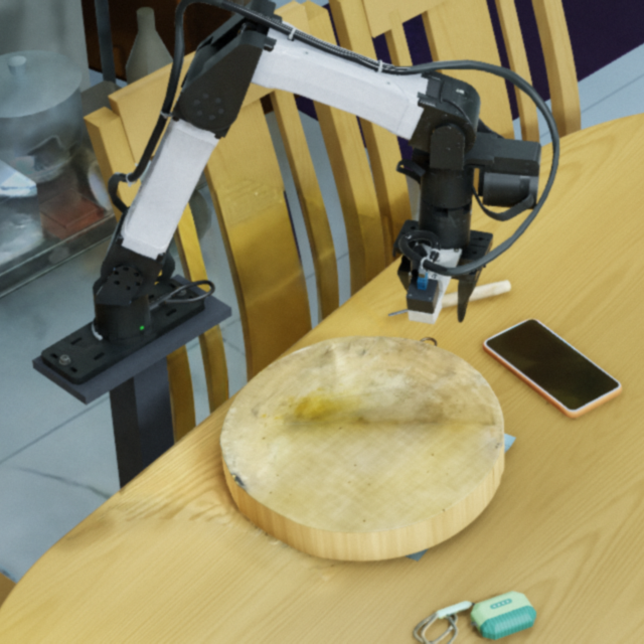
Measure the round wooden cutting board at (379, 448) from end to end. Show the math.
Physical size ≈ 30.4 cm
Opposite edges: (220, 448), (503, 448)
Size in pixels = 503 - 220 = 283 px
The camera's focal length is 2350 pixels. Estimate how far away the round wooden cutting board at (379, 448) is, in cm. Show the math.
Distance from the camera = focal length * physical size / size in pixels = 2350 * 30.4 / 283 = 252.4 cm
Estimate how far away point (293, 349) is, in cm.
273.3
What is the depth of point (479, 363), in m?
2.71
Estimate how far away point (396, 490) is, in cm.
246.5
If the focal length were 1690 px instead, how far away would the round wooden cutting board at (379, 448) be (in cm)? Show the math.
Distance from the camera = focal length * physical size / size in pixels = 1690 * 30.4 / 283 = 181.5 cm
